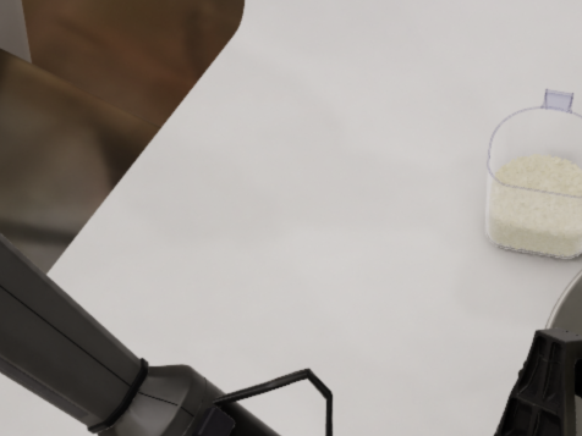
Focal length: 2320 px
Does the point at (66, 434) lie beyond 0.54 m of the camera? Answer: Yes.
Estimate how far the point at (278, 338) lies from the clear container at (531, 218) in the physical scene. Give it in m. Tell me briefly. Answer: They're about 0.17 m apart.
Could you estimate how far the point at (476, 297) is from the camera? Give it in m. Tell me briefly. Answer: Close to 1.39 m.
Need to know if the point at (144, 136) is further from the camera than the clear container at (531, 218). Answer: Yes.
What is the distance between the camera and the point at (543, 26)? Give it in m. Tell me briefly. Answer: 1.50 m from the camera.
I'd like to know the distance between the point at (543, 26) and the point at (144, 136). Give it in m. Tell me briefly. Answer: Estimated: 0.64 m.
